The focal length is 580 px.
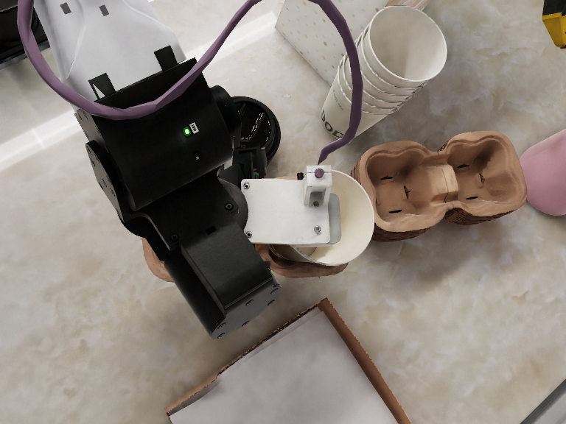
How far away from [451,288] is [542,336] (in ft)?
0.451

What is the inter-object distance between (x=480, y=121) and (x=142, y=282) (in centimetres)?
51.0

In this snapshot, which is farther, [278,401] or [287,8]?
[287,8]

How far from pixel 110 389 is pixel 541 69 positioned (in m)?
0.742

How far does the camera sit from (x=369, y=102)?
0.635 meters

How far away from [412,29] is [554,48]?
1.261ft

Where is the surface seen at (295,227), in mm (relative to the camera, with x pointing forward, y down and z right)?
(458, 13, 10)

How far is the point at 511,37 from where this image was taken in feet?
2.863

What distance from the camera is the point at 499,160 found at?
0.724 metres

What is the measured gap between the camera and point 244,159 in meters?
0.484

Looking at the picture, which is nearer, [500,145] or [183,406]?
[183,406]

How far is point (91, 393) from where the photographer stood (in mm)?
608

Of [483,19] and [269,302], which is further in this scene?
[483,19]

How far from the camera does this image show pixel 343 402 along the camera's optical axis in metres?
0.635

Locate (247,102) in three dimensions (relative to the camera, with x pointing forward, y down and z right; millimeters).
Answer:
(671, -126, -41)

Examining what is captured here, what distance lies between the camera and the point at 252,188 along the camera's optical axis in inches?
18.45

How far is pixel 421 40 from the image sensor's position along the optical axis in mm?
627
